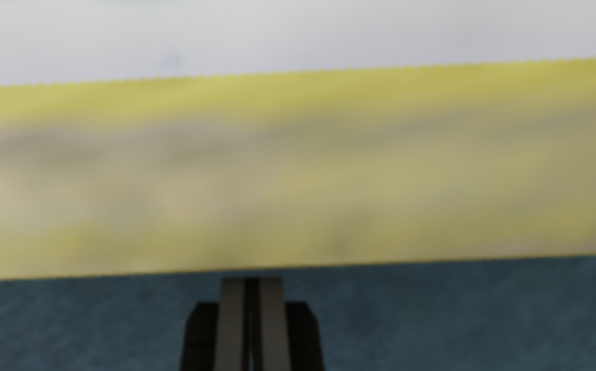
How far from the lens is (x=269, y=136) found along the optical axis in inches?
3.60

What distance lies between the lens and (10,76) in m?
0.080

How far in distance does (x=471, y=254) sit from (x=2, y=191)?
3.83 inches

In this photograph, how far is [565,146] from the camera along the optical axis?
98 millimetres

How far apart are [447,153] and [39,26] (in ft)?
0.244

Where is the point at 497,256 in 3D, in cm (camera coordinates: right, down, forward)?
(4.2, 1.5, 11.3)

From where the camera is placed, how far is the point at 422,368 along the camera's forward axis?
20.7cm

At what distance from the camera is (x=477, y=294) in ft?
0.631

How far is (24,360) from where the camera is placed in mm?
180

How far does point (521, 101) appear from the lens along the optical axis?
9.2 cm

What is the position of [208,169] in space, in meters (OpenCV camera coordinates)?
(-0.017, -0.003, 0.094)

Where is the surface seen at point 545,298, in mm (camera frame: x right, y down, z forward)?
(90, 42, 197)

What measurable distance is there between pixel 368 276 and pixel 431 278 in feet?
0.075

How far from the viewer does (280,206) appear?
10.0 centimetres

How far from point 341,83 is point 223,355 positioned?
5.4cm

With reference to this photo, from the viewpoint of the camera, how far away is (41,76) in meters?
0.081

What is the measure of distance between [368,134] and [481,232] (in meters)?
0.035
